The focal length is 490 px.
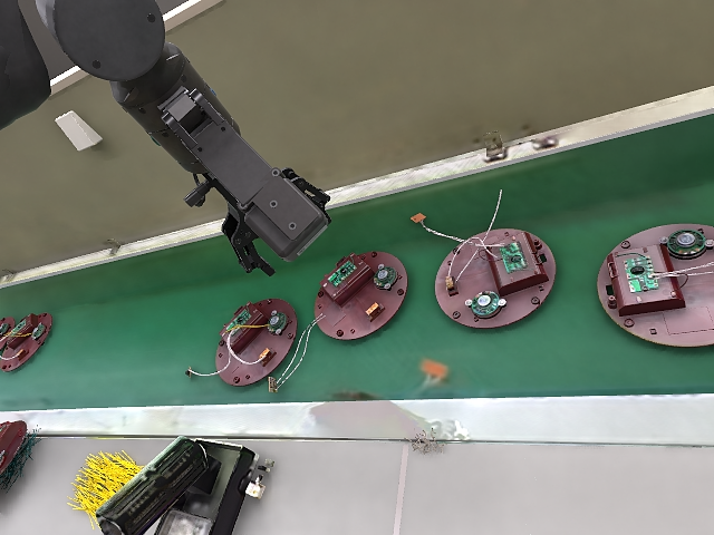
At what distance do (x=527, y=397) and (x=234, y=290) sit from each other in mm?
451

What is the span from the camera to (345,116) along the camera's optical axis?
642 millimetres

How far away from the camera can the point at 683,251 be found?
1.390 feet

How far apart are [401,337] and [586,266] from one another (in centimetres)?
19.8

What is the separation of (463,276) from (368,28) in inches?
11.59

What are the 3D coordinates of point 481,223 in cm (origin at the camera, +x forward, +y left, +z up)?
(57.1, -14.5, 5.1)

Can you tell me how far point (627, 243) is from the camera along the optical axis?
45.8cm

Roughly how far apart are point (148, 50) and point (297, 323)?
37.6 cm

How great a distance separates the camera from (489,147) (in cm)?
62.6

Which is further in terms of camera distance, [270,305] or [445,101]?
[270,305]

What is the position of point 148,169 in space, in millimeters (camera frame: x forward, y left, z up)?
(793, 338, 158)

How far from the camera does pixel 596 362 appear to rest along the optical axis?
0.415 m

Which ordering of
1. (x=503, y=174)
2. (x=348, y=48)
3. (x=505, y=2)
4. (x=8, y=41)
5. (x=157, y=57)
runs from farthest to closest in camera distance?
(x=503, y=174) → (x=348, y=48) → (x=505, y=2) → (x=157, y=57) → (x=8, y=41)

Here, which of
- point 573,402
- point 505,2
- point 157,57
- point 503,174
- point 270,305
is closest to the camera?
point 157,57

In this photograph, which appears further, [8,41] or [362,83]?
[362,83]

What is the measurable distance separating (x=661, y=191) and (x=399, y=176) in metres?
0.318

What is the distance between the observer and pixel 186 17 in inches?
22.25

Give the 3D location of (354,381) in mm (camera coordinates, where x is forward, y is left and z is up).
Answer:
(523, 3, -122)

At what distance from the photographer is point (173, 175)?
79.3 cm

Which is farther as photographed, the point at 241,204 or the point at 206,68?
the point at 206,68

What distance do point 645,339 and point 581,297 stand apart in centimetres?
6.9

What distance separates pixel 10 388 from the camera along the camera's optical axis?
34.13 inches

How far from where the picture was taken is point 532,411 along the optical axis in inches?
16.27
